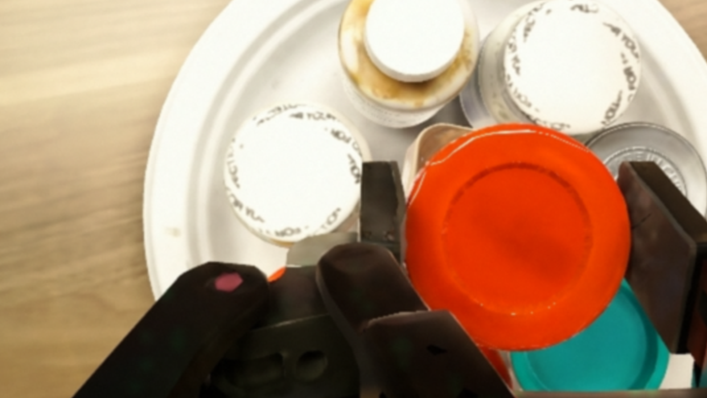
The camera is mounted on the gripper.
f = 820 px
distance camera to point (267, 45) (cm) ... 29.9
depth to point (542, 179) (cm) ... 15.5
true distance point (542, 179) to point (576, 172) (cm) ... 0.6
depth of point (706, 306) (cm) ... 13.4
point (153, 117) camera depth (cm) ... 31.6
depth of point (336, 60) (cm) ... 31.3
